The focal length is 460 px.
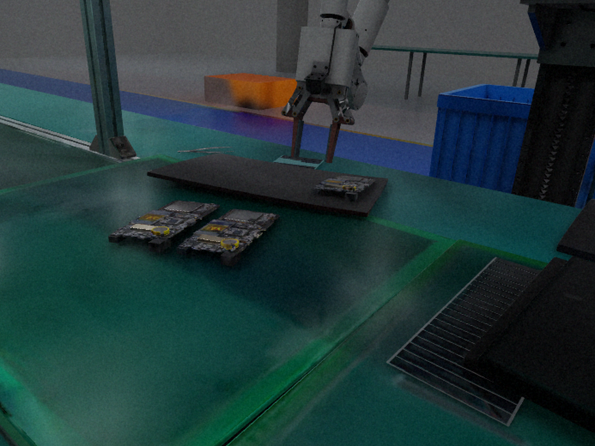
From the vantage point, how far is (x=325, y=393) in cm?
33.6

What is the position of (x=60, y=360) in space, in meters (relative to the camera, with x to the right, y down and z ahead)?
(-0.182, 0.105, 0.352)

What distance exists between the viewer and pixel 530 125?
1088 millimetres

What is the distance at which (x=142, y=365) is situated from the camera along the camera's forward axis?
351mm

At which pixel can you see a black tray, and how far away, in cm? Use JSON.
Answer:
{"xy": [300, 185], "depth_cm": 75.7}

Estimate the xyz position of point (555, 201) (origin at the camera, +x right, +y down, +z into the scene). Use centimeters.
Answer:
(62.7, -5.1, 113.6)

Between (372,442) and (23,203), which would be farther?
(23,203)

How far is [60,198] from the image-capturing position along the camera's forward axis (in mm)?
670

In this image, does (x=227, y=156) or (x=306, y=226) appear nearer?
(x=306, y=226)

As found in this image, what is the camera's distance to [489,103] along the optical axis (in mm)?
1457

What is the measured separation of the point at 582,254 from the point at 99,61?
0.872 m

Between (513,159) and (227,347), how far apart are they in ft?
4.473

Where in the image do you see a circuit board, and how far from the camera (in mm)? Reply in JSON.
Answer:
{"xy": [327, 184], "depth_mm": 724}

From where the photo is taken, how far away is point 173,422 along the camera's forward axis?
0.992 feet

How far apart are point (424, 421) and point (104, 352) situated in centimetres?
24.5

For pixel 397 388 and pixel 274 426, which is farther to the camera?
pixel 397 388

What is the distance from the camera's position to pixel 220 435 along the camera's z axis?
295 millimetres

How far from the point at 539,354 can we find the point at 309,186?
1.535 ft

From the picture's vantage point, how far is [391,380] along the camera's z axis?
35.1cm
